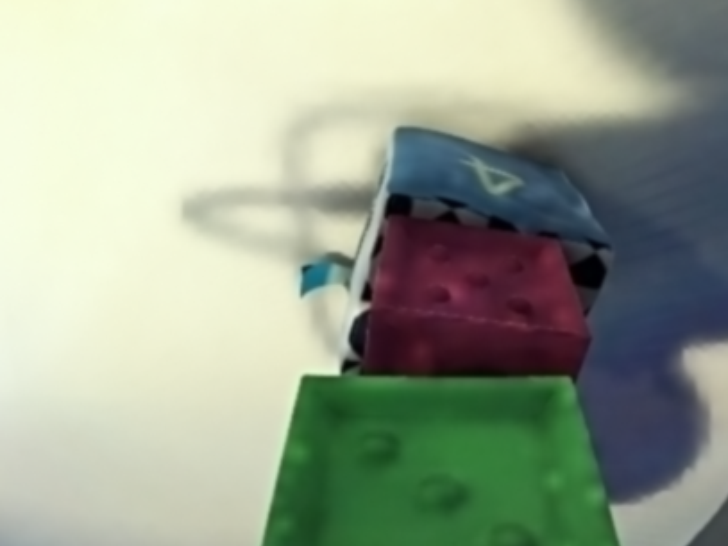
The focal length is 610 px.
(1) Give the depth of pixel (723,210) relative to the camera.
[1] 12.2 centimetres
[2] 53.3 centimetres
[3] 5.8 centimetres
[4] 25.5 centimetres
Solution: 4
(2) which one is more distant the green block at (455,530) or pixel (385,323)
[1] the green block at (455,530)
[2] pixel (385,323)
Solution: 2
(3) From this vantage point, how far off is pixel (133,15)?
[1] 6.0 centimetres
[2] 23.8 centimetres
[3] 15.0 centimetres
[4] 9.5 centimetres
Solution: 2
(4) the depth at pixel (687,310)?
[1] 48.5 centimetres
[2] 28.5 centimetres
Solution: 2
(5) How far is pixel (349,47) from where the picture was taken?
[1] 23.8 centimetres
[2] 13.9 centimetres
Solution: 1
